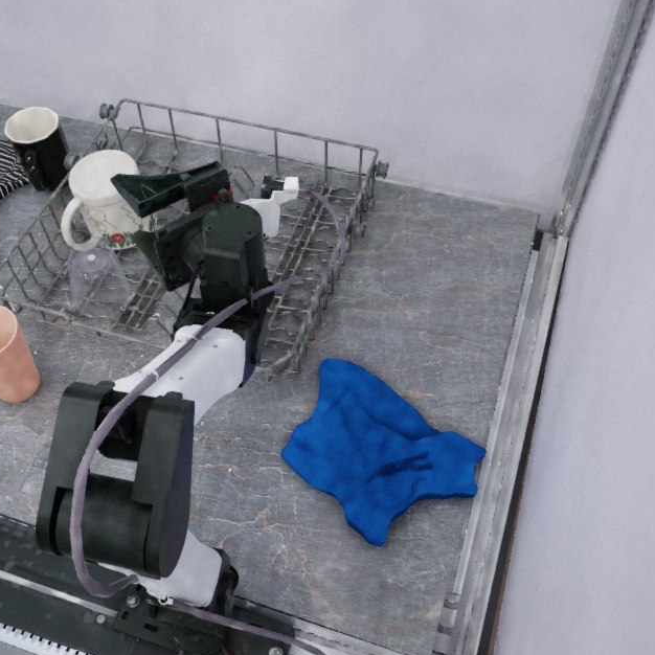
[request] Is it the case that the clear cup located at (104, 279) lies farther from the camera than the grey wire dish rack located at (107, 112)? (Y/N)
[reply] N
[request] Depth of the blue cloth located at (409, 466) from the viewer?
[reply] 38.8 inches
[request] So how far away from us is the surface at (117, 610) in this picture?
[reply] 35.3 inches
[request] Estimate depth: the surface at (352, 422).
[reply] 40.4 inches
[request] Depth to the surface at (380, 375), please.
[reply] 42.7 inches
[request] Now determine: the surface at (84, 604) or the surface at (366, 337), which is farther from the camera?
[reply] the surface at (366, 337)
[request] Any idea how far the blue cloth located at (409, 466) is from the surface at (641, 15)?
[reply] 24.3 inches
